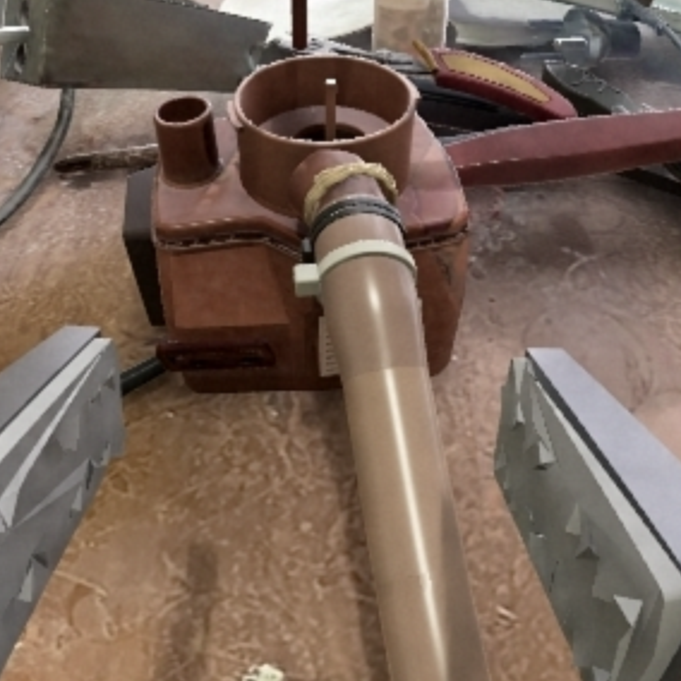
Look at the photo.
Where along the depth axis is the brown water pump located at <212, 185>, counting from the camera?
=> 0.153 meters
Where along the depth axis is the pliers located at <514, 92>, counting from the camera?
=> 0.234 meters
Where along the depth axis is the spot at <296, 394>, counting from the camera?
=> 0.178 meters
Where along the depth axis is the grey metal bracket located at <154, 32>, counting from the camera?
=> 0.213 meters
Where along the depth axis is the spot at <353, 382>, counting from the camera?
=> 0.111 meters
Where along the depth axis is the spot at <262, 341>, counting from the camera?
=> 0.158 meters
